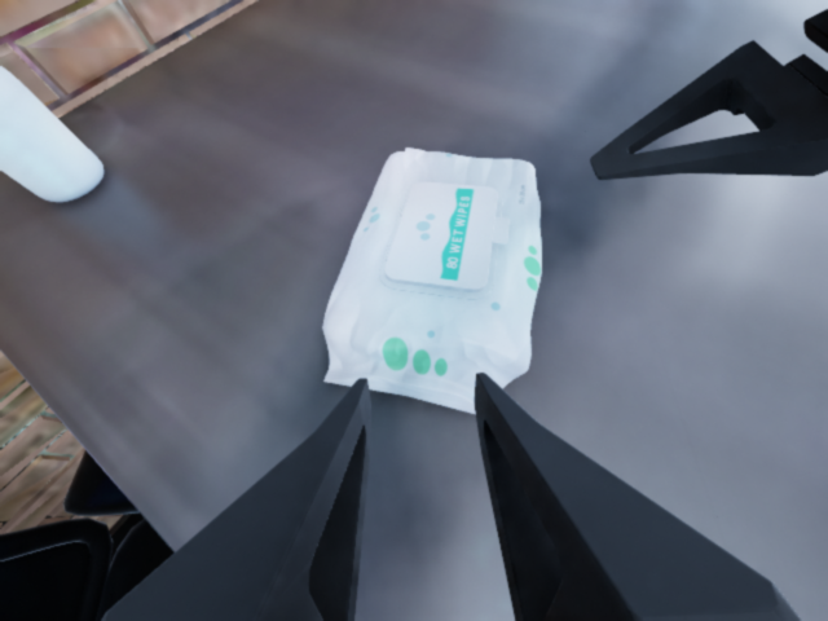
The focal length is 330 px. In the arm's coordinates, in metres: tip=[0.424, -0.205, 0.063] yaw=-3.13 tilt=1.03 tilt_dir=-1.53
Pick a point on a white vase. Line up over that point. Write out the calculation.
White vase: at (26, 153)
Spot straight below the gripper: (429, 431)
Gap right in the image ≈ -0.316 m
Gap up in the image ≈ 0.226 m
Image right, in the arm's axes = (cos(yaw), sin(yaw)) = (cos(-3.13), sin(-3.13)) = (-1.000, -0.012)
Image up, in the arm's axes = (-sin(yaw), cos(yaw)) = (0.012, -1.000)
Move = gap right × image right + gap up × image up = -0.316 × (-1.000, -0.012) + 0.226 × (0.012, -1.000) = (0.319, -0.222) m
New position = tip + move = (0.424, -0.205) + (0.319, -0.222) = (0.743, -0.427) m
Distance to move = √(0.319² + (-0.222)²) = 0.389 m
Lined up to begin with (within 0.02 m)? 0.389 ≥ 0.02, so no
